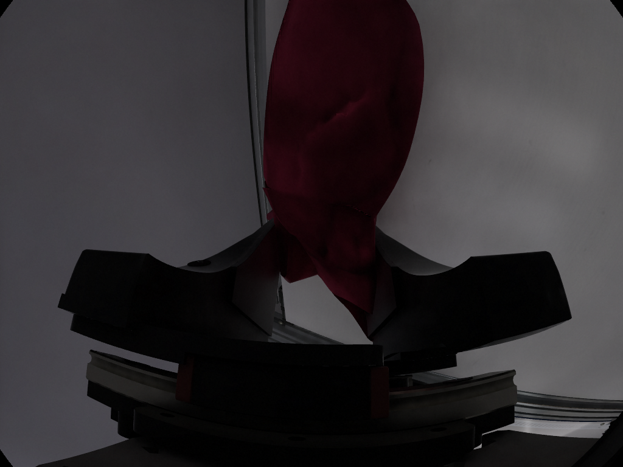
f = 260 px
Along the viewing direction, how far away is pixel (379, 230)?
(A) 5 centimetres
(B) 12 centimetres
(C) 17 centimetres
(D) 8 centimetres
(B)
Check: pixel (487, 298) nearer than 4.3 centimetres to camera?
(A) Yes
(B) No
(A)
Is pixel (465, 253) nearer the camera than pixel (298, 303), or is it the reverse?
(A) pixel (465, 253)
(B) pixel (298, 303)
(A)
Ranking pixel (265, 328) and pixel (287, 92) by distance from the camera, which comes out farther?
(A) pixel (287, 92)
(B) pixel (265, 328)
(B)
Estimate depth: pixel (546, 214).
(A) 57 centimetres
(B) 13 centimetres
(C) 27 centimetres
(B)
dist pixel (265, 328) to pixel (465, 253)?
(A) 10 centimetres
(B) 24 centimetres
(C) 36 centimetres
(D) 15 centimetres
(D)
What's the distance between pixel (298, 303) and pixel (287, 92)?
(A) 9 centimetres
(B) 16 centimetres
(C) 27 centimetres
(C)
